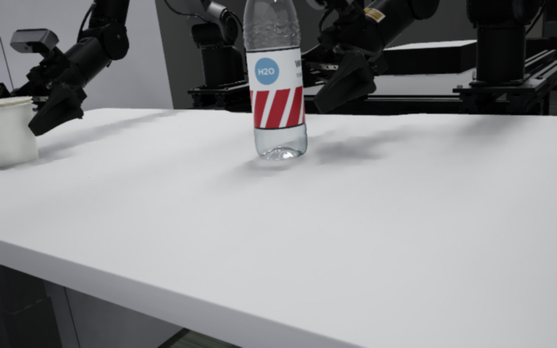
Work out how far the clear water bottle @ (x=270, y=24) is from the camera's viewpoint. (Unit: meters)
0.552
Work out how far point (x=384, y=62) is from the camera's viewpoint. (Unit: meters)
0.583
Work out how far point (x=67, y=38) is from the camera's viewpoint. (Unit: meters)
1.191
